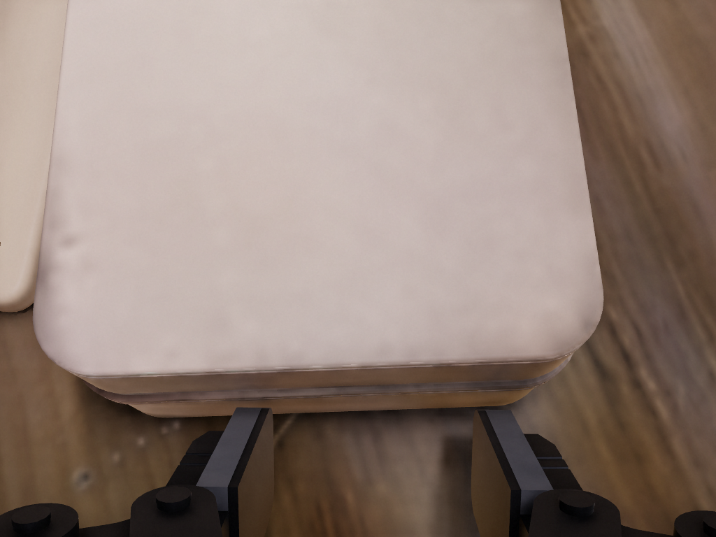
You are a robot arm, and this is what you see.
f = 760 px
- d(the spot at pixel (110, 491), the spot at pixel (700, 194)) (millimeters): 160
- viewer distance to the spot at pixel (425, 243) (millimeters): 134
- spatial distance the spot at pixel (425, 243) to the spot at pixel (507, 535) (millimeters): 50
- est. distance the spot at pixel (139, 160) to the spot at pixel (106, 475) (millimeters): 76
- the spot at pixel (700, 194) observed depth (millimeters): 194
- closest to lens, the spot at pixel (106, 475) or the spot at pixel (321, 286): spot at pixel (321, 286)
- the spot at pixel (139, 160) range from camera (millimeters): 140
